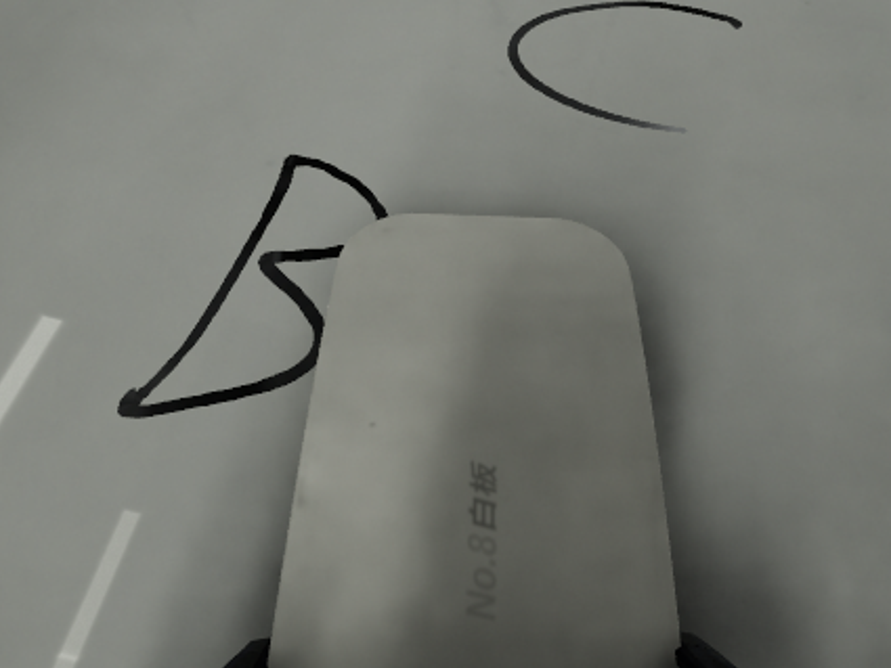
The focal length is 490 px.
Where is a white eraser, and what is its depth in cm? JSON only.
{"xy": [539, 549], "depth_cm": 7.4}
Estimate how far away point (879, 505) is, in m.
0.106
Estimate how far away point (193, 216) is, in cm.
13.5
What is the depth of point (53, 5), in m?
0.169
